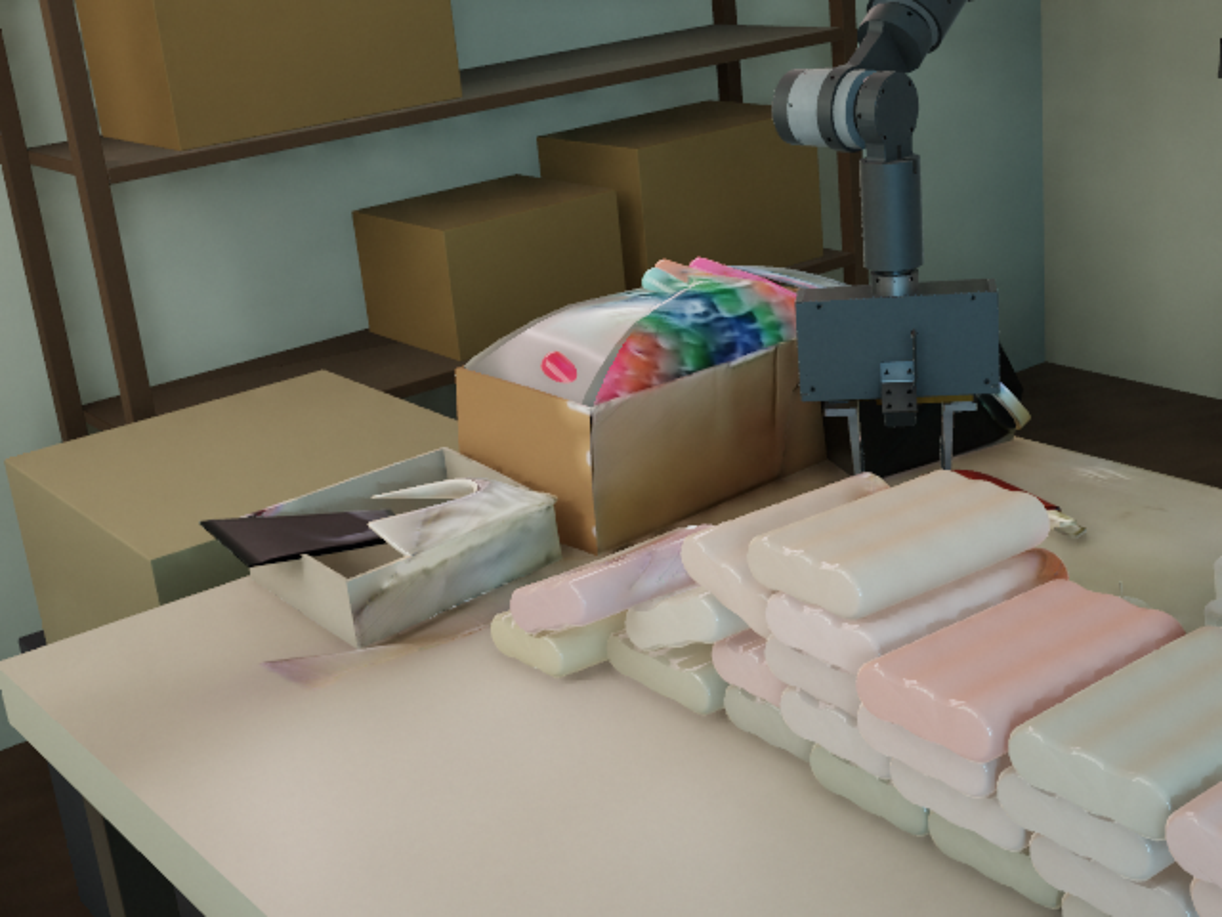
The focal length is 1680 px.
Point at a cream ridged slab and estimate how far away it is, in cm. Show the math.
Pixel: (852, 560)
Endpoints: (773, 590), (1032, 495)
Apparent size = √((1032 − 773)² + (590 − 495)²) = 276 px
Actual size ≈ 17.5 cm
Depth = focal length × actual size ÷ apparent size = 1680 × 17.5 ÷ 276 = 106.5 cm
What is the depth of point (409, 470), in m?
1.538
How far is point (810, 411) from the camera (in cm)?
156.1
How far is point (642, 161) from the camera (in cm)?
290.0
